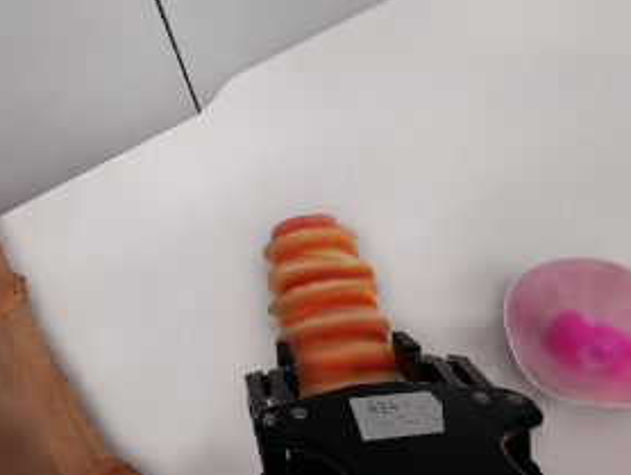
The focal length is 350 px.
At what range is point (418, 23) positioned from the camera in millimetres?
362

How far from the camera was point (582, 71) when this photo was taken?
32.7cm

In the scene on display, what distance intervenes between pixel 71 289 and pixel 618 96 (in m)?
0.437

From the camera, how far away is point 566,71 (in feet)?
1.074

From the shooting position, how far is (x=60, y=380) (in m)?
0.192

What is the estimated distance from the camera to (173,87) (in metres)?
0.301

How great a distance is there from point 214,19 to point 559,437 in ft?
1.174

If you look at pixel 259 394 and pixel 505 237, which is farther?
pixel 505 237

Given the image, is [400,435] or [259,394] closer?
[400,435]

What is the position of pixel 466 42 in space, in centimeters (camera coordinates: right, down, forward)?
(12.8, -18.2, 34.8)

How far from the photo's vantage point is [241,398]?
0.206 meters

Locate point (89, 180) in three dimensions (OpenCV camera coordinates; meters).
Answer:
(-0.205, -0.051, 0.274)

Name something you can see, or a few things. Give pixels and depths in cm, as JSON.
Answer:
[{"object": "pink toy fruit", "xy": [566, 337], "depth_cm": 18.2}]

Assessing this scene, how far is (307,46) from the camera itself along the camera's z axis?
1.151 feet

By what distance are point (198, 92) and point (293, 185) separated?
150mm

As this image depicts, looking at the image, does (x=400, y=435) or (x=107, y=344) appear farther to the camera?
(x=107, y=344)

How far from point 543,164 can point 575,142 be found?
0.106 ft

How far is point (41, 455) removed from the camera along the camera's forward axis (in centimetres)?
17.8
